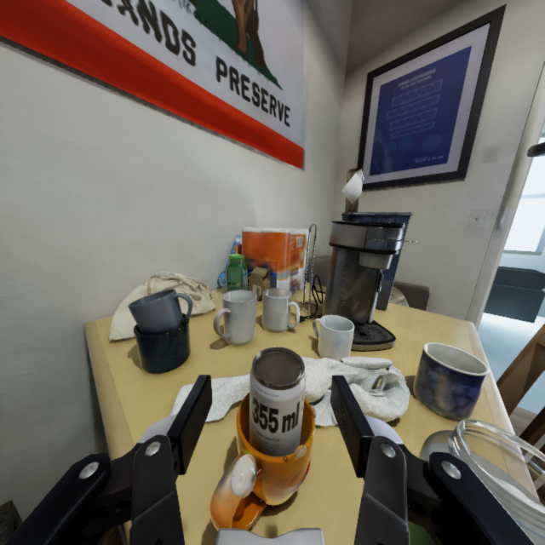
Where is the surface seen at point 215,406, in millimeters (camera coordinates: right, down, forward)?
(-91, 213, 289)

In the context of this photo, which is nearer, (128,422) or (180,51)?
(128,422)

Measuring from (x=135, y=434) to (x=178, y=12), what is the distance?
1.13 m

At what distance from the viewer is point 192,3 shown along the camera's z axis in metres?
0.61

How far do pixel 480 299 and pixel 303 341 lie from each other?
134.2 centimetres

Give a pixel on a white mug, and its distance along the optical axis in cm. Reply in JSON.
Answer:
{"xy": [340, 327], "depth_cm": 46.0}

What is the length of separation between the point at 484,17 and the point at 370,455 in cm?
196.3

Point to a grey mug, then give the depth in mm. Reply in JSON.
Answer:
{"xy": [157, 319], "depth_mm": 352}

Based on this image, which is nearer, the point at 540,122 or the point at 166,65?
the point at 166,65

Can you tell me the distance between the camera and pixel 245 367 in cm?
39.5

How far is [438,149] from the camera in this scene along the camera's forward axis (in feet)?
3.73

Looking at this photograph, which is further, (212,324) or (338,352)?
(212,324)

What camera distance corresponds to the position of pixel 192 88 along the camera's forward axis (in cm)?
65.7

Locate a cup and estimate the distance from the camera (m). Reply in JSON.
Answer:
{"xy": [442, 389], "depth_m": 0.291}

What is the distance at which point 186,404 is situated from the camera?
93 mm

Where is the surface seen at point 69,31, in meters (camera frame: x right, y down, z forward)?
(-0.493, -0.586, 0.442)

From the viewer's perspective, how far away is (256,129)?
89.1 centimetres

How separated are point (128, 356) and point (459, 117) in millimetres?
1908

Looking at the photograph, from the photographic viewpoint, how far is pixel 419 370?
0.33 meters

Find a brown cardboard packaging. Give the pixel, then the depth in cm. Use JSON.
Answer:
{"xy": [352, 197], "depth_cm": 59.2}

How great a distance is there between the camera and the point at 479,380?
270 millimetres
